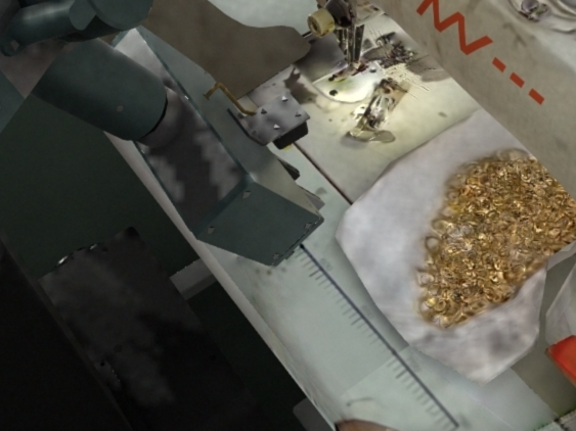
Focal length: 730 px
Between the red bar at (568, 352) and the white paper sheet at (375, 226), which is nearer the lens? the red bar
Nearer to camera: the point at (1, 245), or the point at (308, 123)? the point at (1, 245)
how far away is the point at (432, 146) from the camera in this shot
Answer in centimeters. about 61.7 cm
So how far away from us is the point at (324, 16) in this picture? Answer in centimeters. about 53.8 cm
